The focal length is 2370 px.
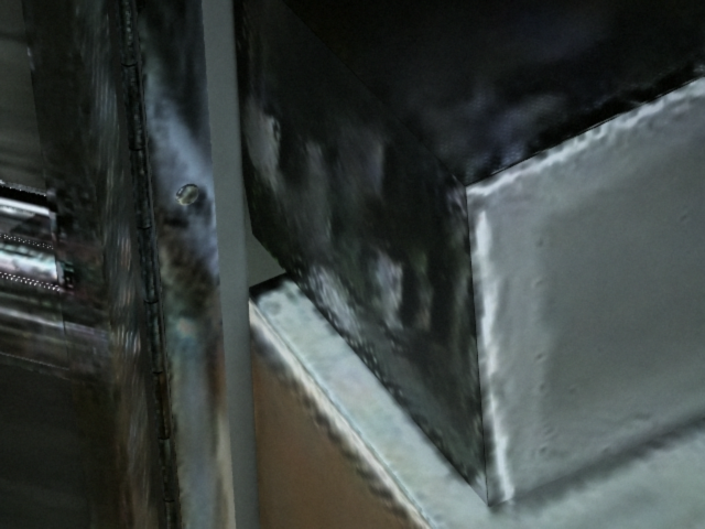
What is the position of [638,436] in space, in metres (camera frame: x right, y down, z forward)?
(0.069, 0.042, 0.572)

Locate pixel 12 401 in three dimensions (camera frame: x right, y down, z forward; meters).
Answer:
(-0.091, 0.037, 0.634)

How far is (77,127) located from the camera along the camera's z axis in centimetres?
53.4

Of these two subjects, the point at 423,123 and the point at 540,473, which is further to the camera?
the point at 540,473

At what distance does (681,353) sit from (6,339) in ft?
0.554

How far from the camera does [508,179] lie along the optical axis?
0.490 metres

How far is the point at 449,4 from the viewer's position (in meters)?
0.523

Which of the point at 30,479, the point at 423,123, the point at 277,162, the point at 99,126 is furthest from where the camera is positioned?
the point at 30,479

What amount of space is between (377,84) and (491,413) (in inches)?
3.25

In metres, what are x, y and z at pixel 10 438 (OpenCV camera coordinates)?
(-0.093, 0.047, 0.645)

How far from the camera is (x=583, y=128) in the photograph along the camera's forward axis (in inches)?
19.39

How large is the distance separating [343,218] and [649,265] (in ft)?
0.248

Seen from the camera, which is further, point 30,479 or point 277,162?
point 30,479

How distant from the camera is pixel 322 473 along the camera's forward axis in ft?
2.006

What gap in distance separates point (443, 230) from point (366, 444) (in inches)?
3.48

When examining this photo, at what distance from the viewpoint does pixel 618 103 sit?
49.7cm

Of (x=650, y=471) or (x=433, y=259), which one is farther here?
(x=650, y=471)

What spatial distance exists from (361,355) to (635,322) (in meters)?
0.081

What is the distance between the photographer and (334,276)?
58.5 centimetres

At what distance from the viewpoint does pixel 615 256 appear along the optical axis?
1.717 ft

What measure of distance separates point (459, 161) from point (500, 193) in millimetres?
11

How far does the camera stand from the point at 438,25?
51.9cm

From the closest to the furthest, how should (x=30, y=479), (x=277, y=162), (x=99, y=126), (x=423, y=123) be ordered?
(x=423, y=123) < (x=99, y=126) < (x=277, y=162) < (x=30, y=479)
